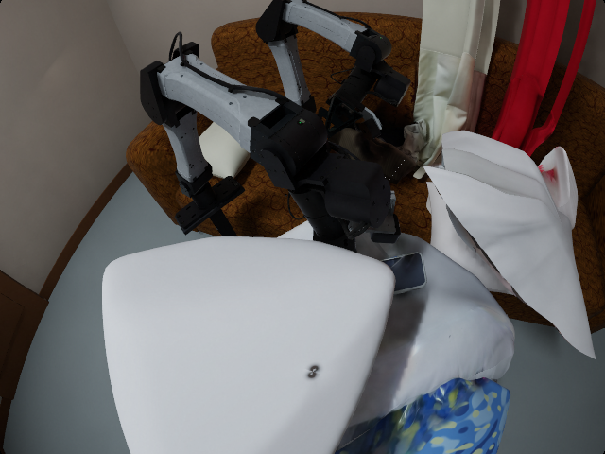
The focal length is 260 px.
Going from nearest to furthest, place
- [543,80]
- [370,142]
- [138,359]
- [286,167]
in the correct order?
[138,359]
[286,167]
[543,80]
[370,142]

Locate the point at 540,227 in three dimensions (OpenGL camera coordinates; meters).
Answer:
(0.398, -0.001, -0.305)

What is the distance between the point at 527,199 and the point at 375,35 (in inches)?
16.66

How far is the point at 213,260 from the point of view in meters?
0.283

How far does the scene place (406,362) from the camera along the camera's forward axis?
342 millimetres

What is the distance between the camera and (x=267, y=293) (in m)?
0.223

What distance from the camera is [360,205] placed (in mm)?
265

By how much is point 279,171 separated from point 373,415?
1.249ft

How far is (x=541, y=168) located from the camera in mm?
470

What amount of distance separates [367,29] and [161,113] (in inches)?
16.93

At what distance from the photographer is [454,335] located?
1.103ft

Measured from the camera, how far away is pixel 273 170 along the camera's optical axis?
283 mm

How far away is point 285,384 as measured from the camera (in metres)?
0.182

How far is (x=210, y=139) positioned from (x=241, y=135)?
2.531 feet

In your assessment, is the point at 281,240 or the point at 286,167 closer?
the point at 286,167

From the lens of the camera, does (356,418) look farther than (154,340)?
Yes

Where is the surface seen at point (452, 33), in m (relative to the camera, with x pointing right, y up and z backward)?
(0.434, 0.560, -0.515)

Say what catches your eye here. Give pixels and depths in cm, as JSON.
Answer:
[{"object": "large white cushion", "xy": [247, 323], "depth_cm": 20.3}]
